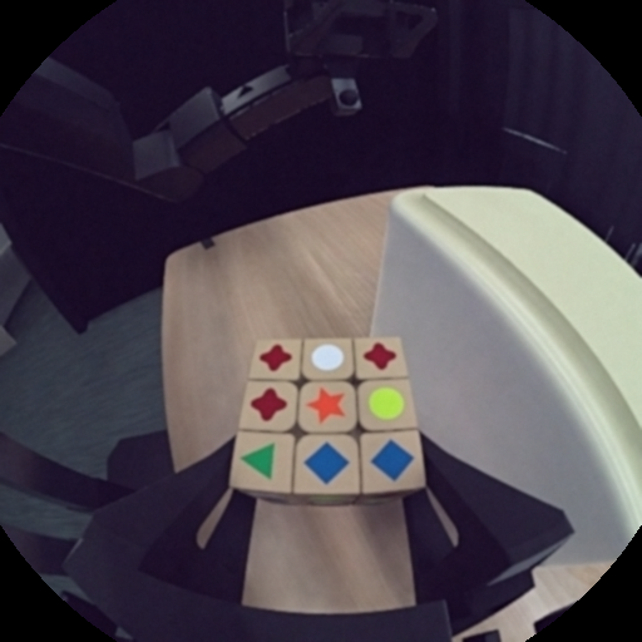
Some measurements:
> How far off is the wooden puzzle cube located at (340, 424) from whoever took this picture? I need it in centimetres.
Around 7.5 centimetres
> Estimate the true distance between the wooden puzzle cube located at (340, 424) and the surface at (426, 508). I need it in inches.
Around 1.9 inches
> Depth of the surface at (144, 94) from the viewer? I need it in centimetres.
Around 65.7 centimetres
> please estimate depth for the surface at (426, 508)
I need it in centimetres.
Around 7.2 centimetres
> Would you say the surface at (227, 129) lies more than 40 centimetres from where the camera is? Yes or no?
No
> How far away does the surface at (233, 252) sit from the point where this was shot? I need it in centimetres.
Around 37.9 centimetres
